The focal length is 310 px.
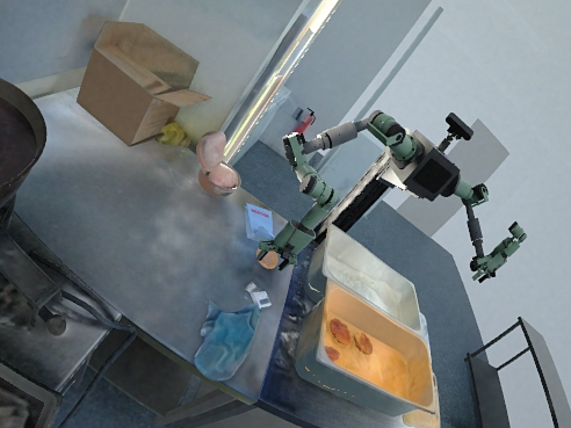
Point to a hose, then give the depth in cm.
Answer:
[80,404], 57.2 cm

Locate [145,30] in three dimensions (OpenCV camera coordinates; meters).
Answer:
(-0.585, -0.767, 1.069)

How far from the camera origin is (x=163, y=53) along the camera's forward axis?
1.108m

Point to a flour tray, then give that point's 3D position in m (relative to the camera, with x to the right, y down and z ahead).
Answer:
(358, 267), at (0.321, 0.240, 1.361)

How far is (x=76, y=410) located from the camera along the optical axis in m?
0.560

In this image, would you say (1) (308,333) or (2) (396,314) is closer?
(1) (308,333)

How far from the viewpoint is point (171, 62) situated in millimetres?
1119

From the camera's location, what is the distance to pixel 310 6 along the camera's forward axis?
44.22 inches

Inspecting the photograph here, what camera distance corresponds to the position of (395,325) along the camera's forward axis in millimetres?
1057

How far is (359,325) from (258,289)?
397 millimetres

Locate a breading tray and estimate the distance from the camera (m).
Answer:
[403,353], 1.112 m

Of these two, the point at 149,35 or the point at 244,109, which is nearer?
the point at 149,35

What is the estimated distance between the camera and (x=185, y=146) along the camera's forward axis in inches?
51.16

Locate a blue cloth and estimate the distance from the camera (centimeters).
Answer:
(222,346), 72.6 centimeters

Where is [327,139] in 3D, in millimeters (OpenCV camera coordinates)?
(162, -276, 1152)

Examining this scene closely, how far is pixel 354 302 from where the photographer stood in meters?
1.030

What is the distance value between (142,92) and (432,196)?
140.8cm

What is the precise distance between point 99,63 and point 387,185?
1.523 meters

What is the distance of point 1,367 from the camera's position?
14.54 inches

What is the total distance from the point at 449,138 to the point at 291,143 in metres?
0.824

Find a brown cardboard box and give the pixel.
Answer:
(134, 73)

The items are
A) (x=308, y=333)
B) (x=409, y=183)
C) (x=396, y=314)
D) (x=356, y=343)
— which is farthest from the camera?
(x=409, y=183)
